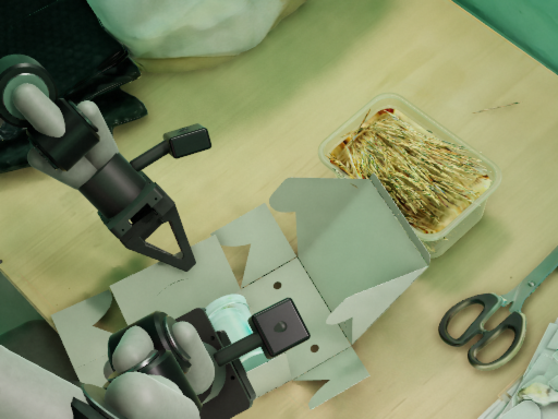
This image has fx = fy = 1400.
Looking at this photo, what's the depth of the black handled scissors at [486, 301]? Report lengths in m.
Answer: 1.44 m
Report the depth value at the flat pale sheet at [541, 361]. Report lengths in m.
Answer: 1.38 m
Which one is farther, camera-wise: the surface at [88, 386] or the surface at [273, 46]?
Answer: the surface at [273, 46]
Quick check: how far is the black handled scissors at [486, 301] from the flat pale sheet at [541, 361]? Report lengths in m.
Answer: 0.09 m
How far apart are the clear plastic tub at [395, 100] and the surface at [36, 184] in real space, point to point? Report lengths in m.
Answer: 0.42 m
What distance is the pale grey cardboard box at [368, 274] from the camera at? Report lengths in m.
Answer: 1.42 m
